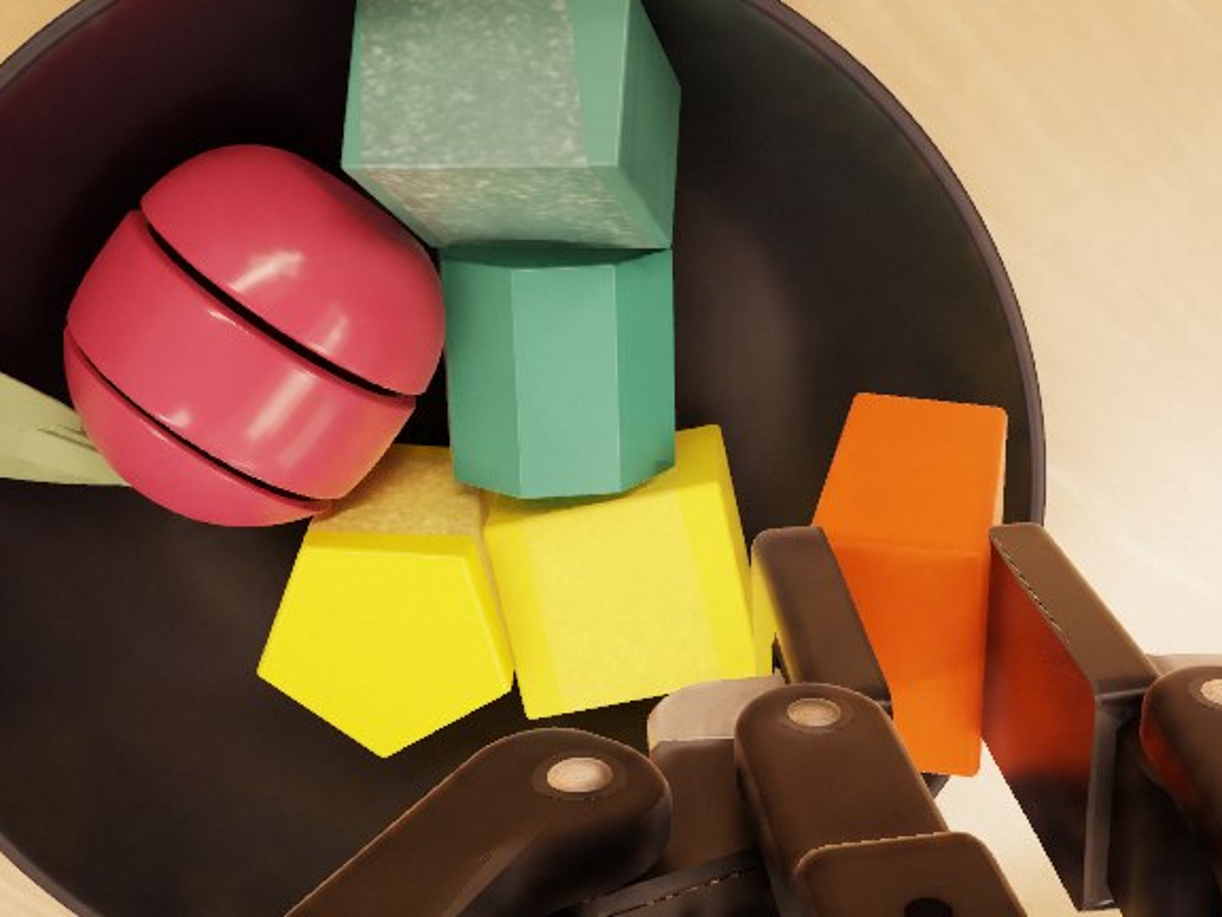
### open gripper how much for the pinkish-red toy near (332, 240)?
Best guess: 47 mm.

